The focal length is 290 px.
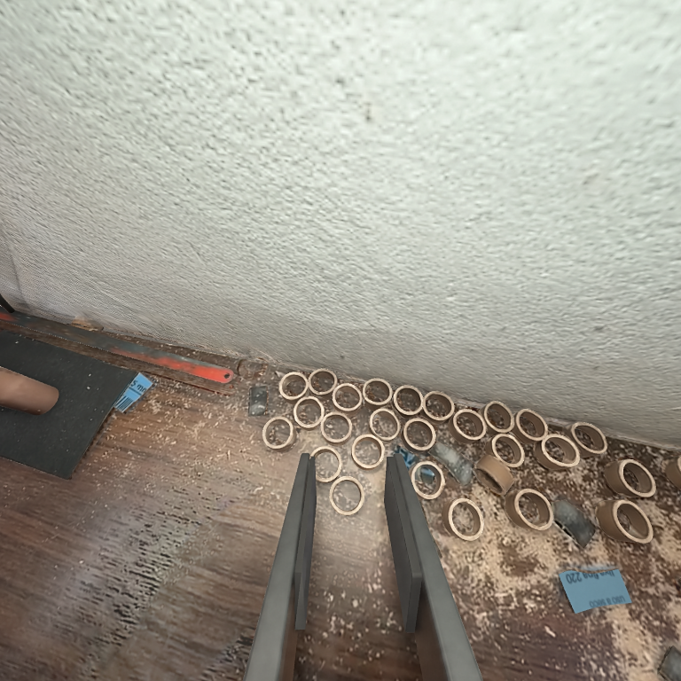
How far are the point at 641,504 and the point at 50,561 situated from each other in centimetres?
34.7

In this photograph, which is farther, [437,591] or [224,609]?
[224,609]

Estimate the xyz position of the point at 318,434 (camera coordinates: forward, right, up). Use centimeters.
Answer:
(20.0, -1.5, -6.4)

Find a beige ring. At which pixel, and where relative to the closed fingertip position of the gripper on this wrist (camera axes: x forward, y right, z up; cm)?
(335, 483), offset (3.4, -0.8, -1.9)

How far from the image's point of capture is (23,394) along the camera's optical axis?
185mm

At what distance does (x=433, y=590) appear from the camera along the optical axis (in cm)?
8.4

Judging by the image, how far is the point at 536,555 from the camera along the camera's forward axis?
0.17m

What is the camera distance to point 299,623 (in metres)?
0.09

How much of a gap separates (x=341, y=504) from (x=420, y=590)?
3.77 inches

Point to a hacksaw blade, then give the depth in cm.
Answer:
[150,356], 22.6 cm

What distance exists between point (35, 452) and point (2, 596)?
0.07m

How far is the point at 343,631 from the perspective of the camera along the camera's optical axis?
15.1 cm

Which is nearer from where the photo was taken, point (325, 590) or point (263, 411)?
point (325, 590)

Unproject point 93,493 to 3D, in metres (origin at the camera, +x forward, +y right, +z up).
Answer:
(0.183, -0.154, -0.096)

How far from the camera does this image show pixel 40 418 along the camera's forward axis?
20.1 centimetres

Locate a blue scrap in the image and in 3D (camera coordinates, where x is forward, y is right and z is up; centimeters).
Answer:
(611,582), at (15.8, 14.5, -13.0)

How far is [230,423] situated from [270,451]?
0.116ft

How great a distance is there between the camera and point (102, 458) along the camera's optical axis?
0.634ft

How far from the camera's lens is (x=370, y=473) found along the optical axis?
18.7 centimetres
